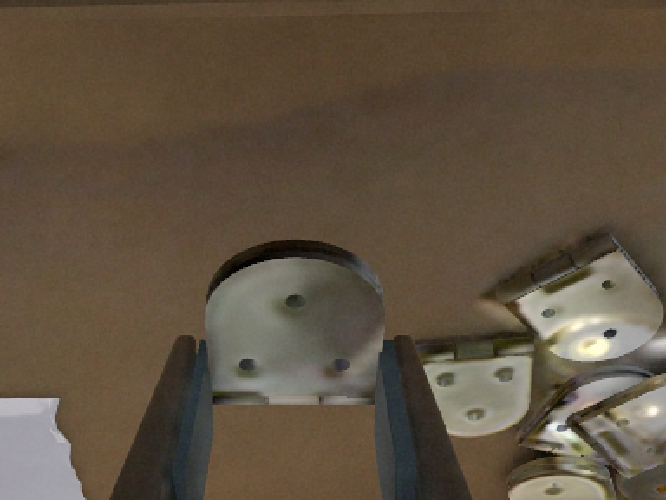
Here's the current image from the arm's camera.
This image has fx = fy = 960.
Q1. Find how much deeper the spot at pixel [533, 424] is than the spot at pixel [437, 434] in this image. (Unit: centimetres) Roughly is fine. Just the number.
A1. 15

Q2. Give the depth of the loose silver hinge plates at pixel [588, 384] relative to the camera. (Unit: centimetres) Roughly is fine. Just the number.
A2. 28

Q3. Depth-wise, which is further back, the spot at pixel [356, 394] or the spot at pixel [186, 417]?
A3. spot at pixel [356, 394]

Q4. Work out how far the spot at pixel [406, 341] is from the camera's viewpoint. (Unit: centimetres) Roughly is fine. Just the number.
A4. 18

